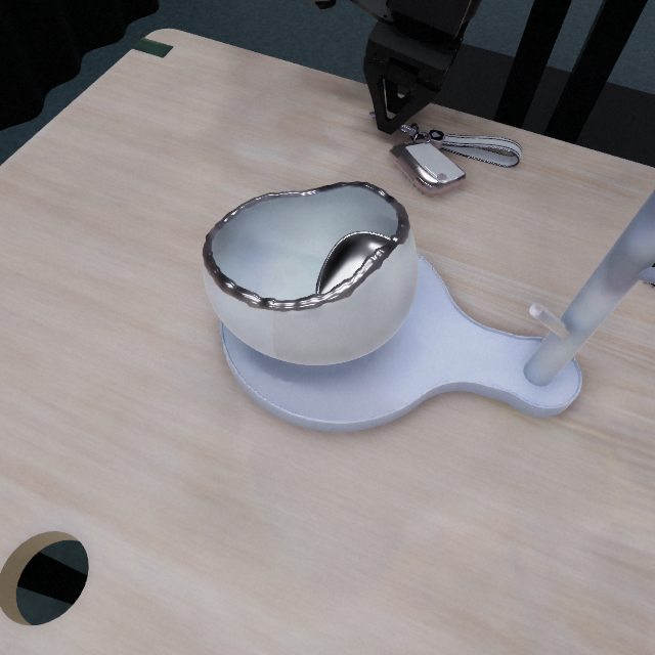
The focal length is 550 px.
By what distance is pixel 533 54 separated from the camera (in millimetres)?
864

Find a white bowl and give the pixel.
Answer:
[292,292]

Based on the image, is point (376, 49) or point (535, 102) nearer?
point (376, 49)

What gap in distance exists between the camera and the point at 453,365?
0.380 meters

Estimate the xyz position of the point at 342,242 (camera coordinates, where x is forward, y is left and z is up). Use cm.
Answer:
(30.6, -0.8, 4.7)

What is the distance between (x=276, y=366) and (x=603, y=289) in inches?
8.01

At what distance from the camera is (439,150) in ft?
1.644

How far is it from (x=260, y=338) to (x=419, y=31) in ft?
0.913

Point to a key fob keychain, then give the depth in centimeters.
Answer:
(438,166), 48.7 centimeters

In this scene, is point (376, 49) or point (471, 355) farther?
point (376, 49)

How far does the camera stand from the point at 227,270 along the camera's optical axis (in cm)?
37.5

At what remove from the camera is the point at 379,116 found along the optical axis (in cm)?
50.4

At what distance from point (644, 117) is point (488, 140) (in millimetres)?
826

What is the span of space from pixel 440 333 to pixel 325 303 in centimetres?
13.2

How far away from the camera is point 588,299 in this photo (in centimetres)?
29.8

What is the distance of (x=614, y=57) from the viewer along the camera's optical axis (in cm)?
82.1

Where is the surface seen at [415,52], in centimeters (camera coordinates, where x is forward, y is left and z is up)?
(42.0, -6.7, 20.9)

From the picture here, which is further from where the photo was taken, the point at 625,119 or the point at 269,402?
the point at 625,119

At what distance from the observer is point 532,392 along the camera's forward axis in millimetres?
371
